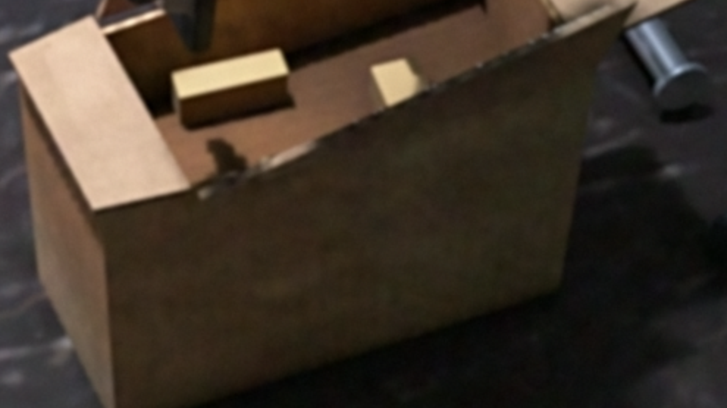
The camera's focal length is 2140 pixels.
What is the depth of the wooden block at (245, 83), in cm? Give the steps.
Physical size ≈ 4.2 cm
Opposite edges: (173, 100), (287, 74)
Size in pixels = √((287 - 173)² + (100 - 74)²) = 117 px
Depth = focal length × physical size / size in pixels = 2140 × 4.2 / 117 = 76.8 cm
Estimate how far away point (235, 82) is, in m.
0.771
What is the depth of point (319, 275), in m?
0.763
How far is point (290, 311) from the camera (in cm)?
77.2
